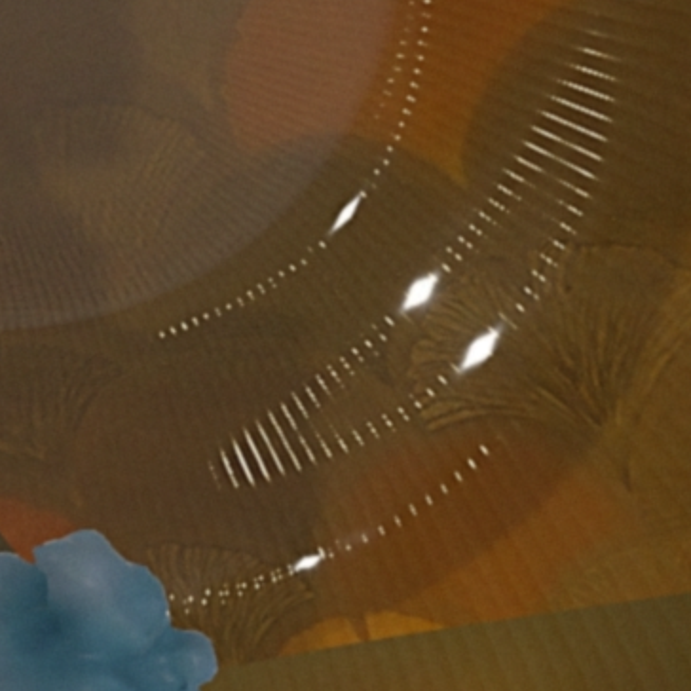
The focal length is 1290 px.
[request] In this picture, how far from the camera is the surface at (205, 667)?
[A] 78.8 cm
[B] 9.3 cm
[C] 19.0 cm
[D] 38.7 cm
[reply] [B] 9.3 cm
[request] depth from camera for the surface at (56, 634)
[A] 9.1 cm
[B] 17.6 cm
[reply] [A] 9.1 cm
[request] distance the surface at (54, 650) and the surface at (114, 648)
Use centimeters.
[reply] 0.4 cm
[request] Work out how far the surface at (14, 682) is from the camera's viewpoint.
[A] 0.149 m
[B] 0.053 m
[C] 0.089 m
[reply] [C] 0.089 m
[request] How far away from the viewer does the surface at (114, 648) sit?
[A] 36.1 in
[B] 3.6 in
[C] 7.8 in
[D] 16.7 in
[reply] [B] 3.6 in
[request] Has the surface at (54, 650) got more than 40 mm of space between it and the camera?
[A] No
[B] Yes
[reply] [B] Yes
